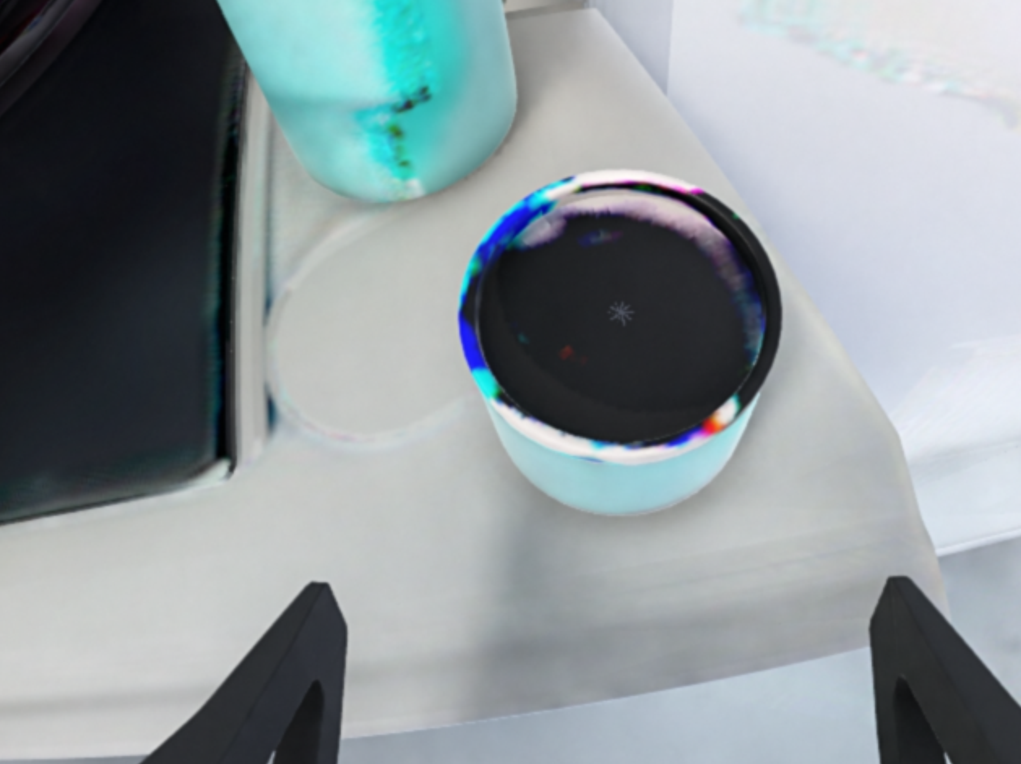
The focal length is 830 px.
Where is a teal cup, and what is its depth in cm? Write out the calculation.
Position in the image: (684, 325)
Opposite edges: (560, 180), (697, 490)
Span in pixels = sqrt((697 - 560)^2 + (490 - 180)^2) = 339 px
True span ≈ 7.2 cm
Depth = focal length * true span / span in pixels = 830 * 7.2 / 339 = 17.6 cm
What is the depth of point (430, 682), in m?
0.181
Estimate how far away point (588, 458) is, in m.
0.149
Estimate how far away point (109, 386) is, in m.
0.202
